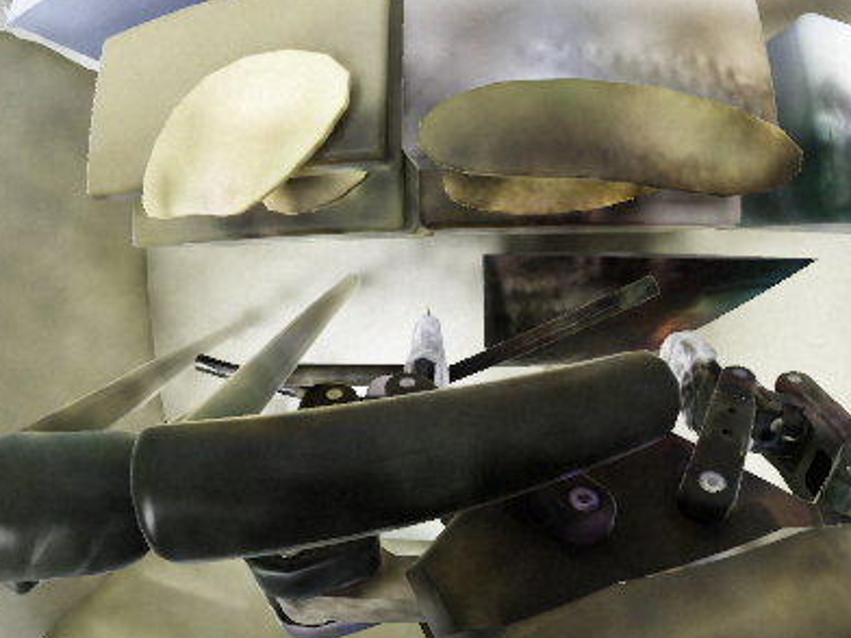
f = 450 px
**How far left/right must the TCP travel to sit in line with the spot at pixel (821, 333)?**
right 212 mm

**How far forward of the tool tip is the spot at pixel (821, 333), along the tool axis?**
63 mm

